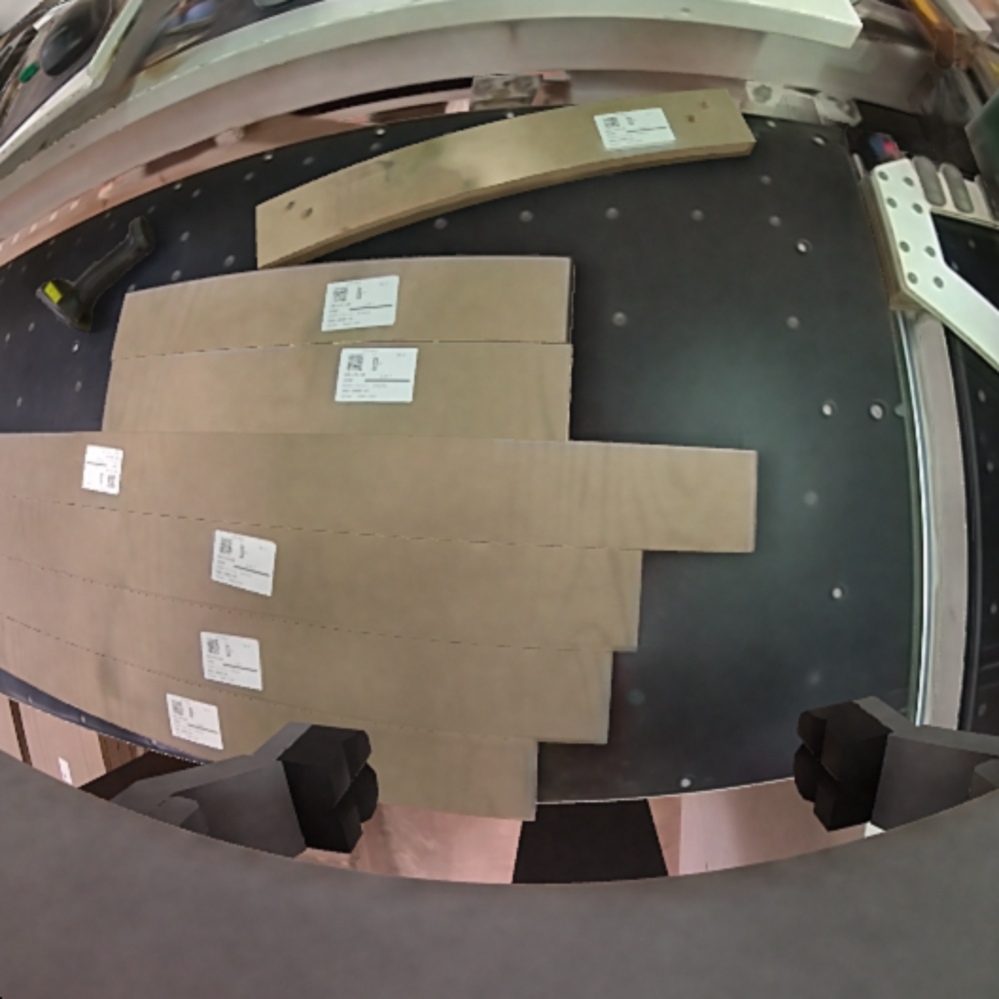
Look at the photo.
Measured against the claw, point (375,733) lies left.
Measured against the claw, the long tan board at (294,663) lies left.
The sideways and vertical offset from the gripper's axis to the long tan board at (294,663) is 21.1 centimeters to the left and 8.9 centimeters down.
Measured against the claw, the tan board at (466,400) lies left.
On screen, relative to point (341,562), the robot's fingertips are lower.
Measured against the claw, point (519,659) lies left.
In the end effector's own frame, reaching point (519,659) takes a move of 3.7 centimeters to the left, 7.4 centimeters down and 26.5 centimeters forward.
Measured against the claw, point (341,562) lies left.
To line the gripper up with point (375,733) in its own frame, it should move 14.7 centimeters to the left and 13.8 centimeters down.
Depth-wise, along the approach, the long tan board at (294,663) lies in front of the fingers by 26.5 centimeters.
